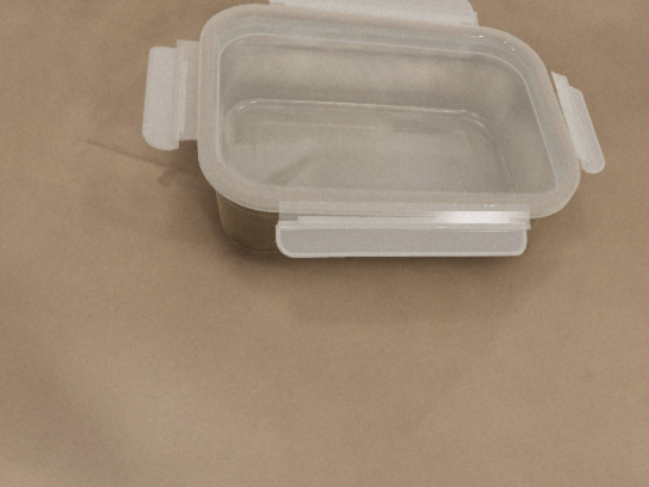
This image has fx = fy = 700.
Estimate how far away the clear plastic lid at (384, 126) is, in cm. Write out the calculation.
Real size ≈ 23.2 cm
Opposite edges: (144, 100), (602, 151)
Size in the image = √((602 − 144)² + (151 − 100)²) = 461 px
Depth = focal length × real size ÷ size in the image = 700 × 23.2 ÷ 461 = 35.2 cm
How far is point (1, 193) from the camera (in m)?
0.351
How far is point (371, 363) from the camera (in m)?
0.342
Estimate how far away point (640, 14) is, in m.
0.568
